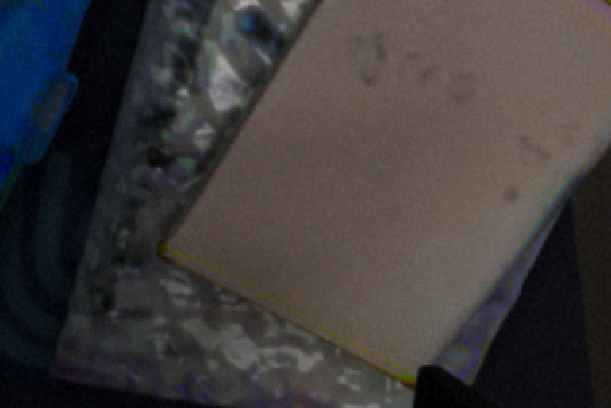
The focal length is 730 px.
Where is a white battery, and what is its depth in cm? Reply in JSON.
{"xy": [376, 126], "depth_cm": 13.6}
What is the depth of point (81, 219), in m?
0.15
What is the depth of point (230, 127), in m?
0.14
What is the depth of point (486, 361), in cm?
17.3
